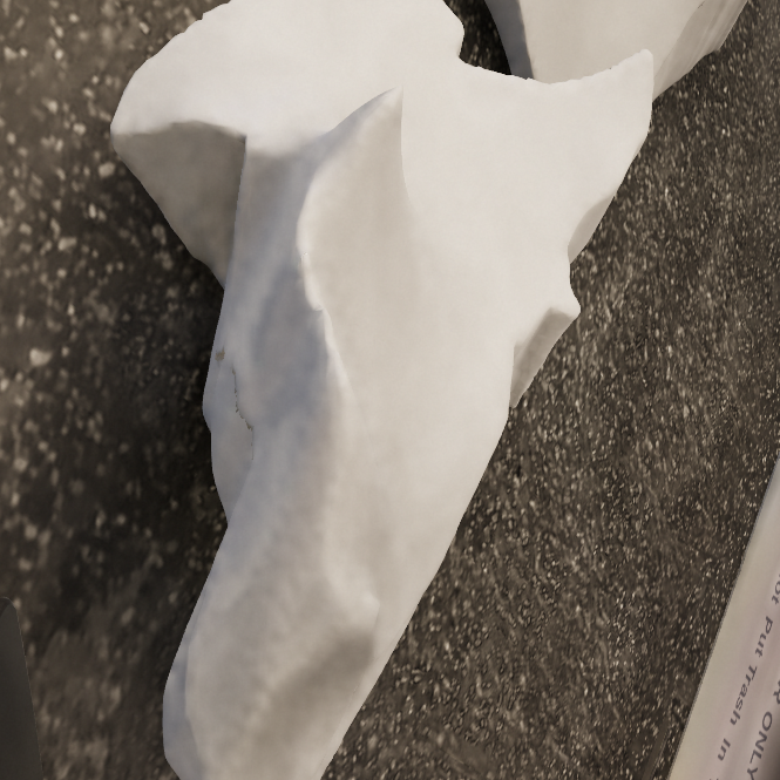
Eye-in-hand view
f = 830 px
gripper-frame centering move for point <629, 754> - Right: 0.11 m, then down: 0.22 m
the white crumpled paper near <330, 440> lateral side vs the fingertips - Left
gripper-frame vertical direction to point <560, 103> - Up
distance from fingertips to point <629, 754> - 0.32 m
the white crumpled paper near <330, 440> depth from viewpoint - 0.10 m
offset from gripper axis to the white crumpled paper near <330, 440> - Left: 0.01 m, then up: 0.01 m
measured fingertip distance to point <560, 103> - 0.13 m
